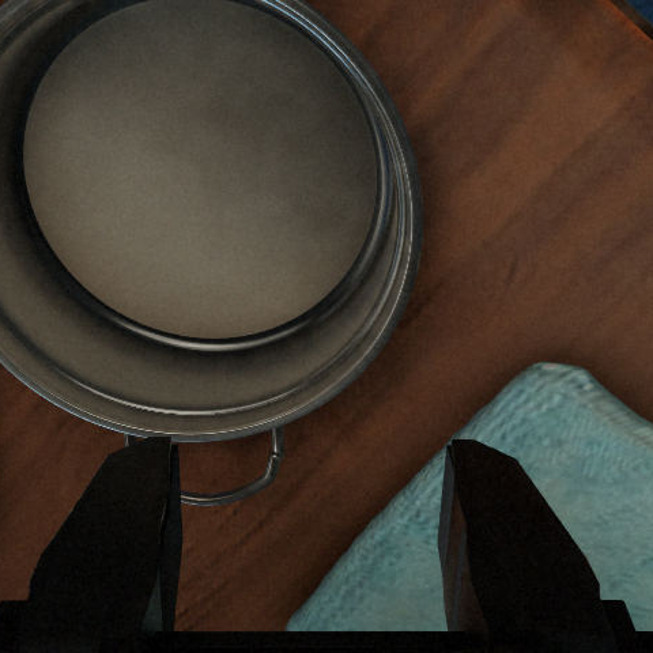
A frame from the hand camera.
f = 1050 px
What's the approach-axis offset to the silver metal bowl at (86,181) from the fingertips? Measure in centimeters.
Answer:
7.4 centimeters
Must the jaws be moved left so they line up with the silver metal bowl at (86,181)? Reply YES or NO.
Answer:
YES
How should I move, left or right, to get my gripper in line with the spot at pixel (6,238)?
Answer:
left
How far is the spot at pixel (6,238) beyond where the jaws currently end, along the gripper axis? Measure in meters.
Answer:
0.067 meters
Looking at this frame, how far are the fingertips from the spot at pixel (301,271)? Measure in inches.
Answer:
2.8 inches
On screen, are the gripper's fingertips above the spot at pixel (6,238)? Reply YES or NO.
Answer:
NO
